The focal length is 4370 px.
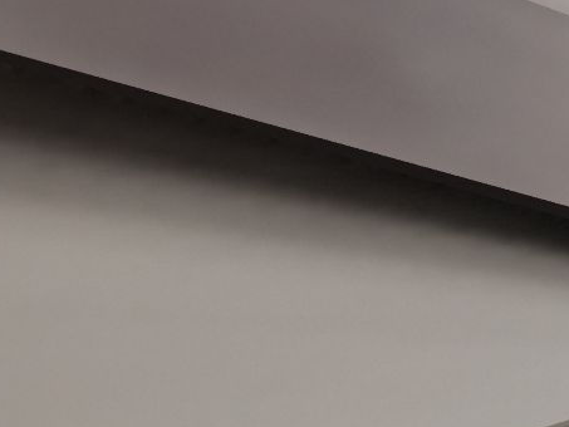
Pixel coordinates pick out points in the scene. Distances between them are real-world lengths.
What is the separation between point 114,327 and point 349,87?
0.111ft

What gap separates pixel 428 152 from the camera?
1.326 feet

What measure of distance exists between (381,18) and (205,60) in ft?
0.061

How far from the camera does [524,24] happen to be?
0.420m

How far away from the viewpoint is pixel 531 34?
16.49 inches

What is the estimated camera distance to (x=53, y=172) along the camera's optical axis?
415 millimetres

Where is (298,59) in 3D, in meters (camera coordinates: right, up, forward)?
(0.001, 0.015, 0.414)

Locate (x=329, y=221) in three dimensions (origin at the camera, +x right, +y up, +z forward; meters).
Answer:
(0.004, -0.001, 0.408)

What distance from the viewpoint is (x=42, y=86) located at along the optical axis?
0.426 meters

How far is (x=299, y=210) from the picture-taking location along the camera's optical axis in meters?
0.409

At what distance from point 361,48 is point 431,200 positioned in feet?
0.055

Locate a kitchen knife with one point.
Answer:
(320, 34)

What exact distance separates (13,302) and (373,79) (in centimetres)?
4.1

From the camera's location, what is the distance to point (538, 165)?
1.325 ft

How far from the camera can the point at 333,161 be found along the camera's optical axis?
415 millimetres
